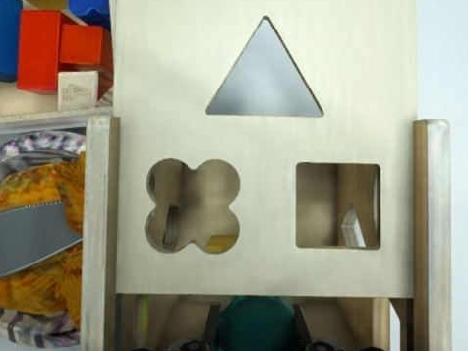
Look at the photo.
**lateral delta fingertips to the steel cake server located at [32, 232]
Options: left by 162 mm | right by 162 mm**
left by 162 mm

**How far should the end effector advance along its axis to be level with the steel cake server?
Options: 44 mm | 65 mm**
65 mm

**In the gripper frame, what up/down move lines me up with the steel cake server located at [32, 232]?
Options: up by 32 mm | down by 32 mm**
up by 32 mm

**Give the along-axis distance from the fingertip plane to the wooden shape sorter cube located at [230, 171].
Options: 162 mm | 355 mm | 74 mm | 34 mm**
74 mm

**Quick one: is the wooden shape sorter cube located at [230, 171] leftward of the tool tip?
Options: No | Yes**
Yes

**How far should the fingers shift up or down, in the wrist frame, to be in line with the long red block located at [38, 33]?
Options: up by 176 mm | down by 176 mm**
up by 176 mm

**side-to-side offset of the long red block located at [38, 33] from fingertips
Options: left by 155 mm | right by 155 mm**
left by 155 mm

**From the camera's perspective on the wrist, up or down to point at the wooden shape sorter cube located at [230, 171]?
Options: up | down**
up

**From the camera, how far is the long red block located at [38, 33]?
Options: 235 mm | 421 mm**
235 mm

